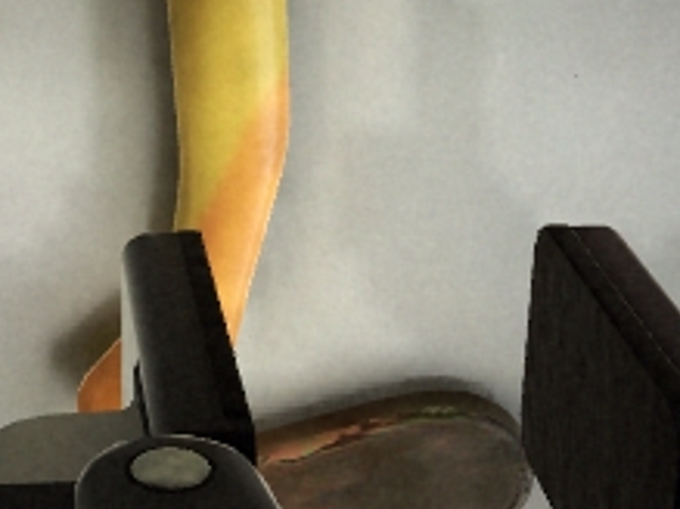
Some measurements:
Tell me how far it is between point column 234, row 88 and point column 588, row 184. [cm] Digits only. 4.8
Tell me how far it is between point column 526, row 398 and the orange yellow wavy stick at column 243, row 103. [cm] Digits only. 6.0
Tell me how far it is between point column 131, row 330 and point column 473, row 501. [cm] Digits only. 12.7
Tell me how far it is between point column 271, row 308 and point column 246, row 373. [cm] Digits only. 1.2
Is point column 234, row 88 more than 10 cm from where the picture was taken? Yep
What's the depth of point column 271, row 308 in this frame, in cm? Digits only. 25.3
Which one is more distant from the lens: the orange yellow wavy stick at column 243, row 103 or point column 131, row 330? orange yellow wavy stick at column 243, row 103
How far does the camera sit from point column 588, row 184, in cm? Digits only. 24.1
